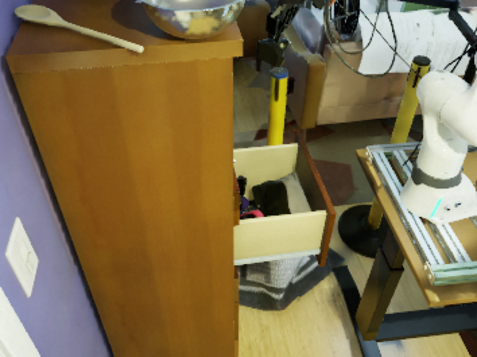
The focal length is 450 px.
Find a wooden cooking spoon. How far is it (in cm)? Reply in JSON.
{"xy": [31, 15], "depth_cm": 85.5}
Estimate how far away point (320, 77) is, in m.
2.482
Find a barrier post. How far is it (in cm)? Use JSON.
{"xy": [280, 74], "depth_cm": 158.6}
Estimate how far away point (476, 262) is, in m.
1.149
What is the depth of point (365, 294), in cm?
166.9
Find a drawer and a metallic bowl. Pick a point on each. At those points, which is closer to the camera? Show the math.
Drawer: pixel (235, 210), depth ≈ 108.9 cm
Metallic bowl: pixel (196, 2), depth ≈ 87.2 cm
Depths: 87.2 < 108.9
Closer to the camera: metallic bowl
